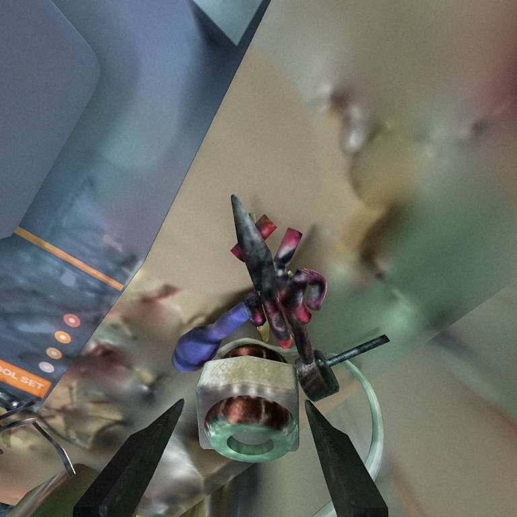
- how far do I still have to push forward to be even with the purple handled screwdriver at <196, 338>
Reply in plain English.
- The forward distance from the fingertips along the approach axis to the purple handled screwdriver at <196, 338> is 14 millimeters.
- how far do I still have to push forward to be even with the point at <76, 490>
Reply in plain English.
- The forward distance from the fingertips along the approach axis to the point at <76, 490> is 111 millimeters.
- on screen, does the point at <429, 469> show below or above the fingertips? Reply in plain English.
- The point at <429, 469> appears below the fingertips in the frame.
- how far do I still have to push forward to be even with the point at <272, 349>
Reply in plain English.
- The forward distance from the fingertips along the approach axis to the point at <272, 349> is 24 millimeters.
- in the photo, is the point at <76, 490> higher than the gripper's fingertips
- No.
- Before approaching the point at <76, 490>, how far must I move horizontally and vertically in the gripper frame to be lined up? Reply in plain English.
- The sideways and vertical offset from the gripper's axis to the point at <76, 490> is 233 millimeters left and 198 millimeters down.
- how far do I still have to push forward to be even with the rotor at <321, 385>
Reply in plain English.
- The forward distance from the fingertips along the approach axis to the rotor at <321, 385> is 18 millimeters.
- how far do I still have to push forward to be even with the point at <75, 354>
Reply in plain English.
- The forward distance from the fingertips along the approach axis to the point at <75, 354> is 46 millimeters.
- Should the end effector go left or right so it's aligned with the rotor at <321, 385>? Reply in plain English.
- To line up with the rotor at <321, 385>, the gripper must shift right.
